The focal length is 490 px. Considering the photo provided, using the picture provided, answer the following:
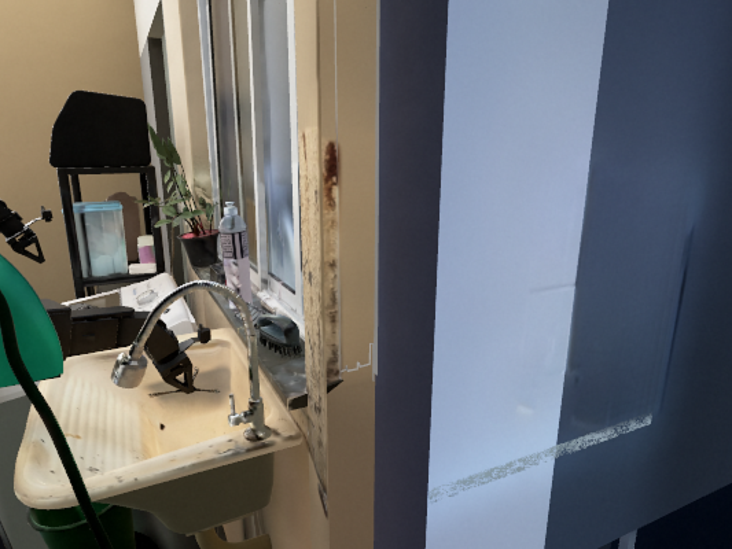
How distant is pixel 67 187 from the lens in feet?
5.34

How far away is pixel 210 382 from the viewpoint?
124.8 centimetres

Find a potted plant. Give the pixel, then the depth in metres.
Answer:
[198,254], 1.576 metres

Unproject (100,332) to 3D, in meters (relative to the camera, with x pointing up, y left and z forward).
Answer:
(-0.113, 0.516, 0.920)

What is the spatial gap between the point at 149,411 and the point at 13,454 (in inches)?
14.25

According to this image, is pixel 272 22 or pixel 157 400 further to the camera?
pixel 157 400

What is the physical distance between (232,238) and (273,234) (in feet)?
0.45

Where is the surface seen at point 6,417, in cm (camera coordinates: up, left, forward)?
(-34.9, 88.0, 114.6)

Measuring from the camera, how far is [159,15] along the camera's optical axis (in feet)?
7.00

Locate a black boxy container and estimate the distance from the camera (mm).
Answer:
(120, 122), 1663 mm

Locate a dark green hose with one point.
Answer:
(88,512)

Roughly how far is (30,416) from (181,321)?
0.46 m

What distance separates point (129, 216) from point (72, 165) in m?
0.40

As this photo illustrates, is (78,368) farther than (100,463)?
Yes

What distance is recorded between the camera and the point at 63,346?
845 millimetres

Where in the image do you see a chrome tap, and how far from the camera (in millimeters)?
[254,408], 808 millimeters

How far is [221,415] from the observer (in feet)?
4.12

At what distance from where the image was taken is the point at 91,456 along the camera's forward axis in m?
0.87

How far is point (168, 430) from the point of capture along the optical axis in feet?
3.91

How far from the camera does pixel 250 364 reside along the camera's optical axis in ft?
2.61

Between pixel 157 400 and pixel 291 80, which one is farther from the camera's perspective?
pixel 157 400
